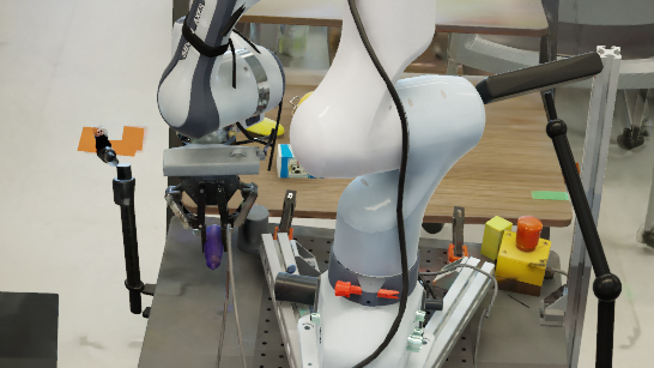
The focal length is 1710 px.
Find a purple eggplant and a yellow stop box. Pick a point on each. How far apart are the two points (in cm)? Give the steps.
Purple eggplant: pixel (210, 253), depth ≈ 247.0 cm
Yellow stop box: pixel (518, 259), depth ≈ 251.6 cm
Difference across the image ≈ 44.9 cm
Depth difference = 251.6 - 247.0 = 4.6 cm
Total distance = sqrt(difference across the image^2 + depth difference^2) = sqrt(44.9^2 + 4.6^2) = 45.1 cm
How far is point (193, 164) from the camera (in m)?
2.34
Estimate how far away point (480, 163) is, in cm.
286.5
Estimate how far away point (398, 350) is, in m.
2.21
